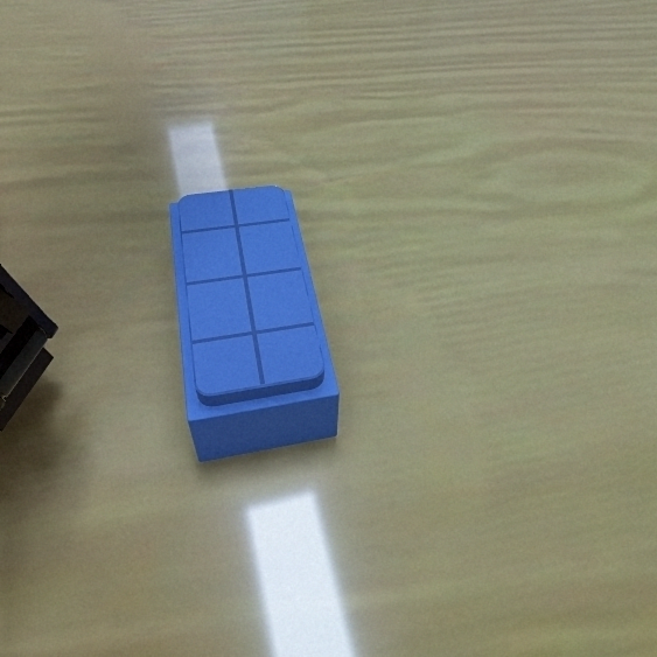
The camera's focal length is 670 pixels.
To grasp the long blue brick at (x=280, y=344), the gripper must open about 3.1 cm.
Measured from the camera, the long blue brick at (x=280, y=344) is 14.3 cm away.
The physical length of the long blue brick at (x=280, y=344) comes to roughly 6.5 cm.
